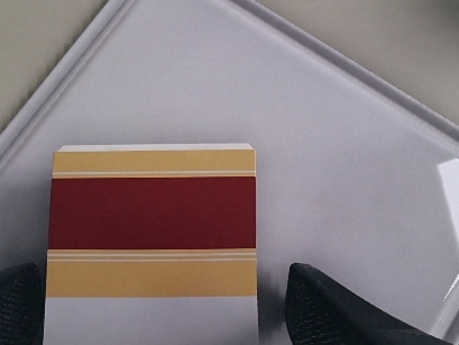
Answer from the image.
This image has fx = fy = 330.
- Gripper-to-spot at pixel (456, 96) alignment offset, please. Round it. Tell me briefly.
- That's 0.13 m to the right and 0.06 m up.
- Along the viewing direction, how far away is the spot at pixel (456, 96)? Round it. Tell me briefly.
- Looks like 0.15 m.
